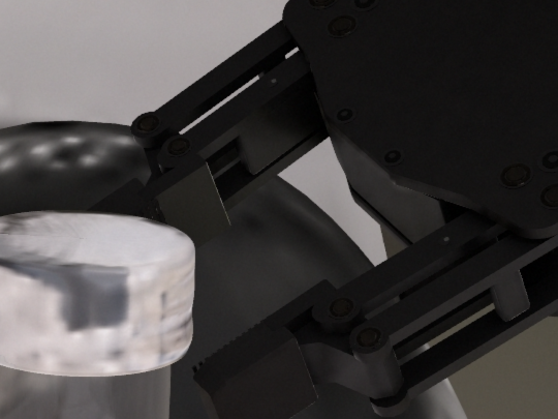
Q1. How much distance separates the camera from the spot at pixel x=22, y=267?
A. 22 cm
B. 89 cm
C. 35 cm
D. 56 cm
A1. D

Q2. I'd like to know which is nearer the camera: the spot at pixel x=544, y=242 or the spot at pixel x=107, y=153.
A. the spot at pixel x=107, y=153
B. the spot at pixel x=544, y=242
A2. B

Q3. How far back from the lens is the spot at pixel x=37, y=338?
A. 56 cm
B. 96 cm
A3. A

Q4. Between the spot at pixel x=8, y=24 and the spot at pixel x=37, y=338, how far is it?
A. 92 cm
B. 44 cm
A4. A

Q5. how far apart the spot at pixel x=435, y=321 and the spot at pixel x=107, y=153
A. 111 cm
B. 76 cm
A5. B

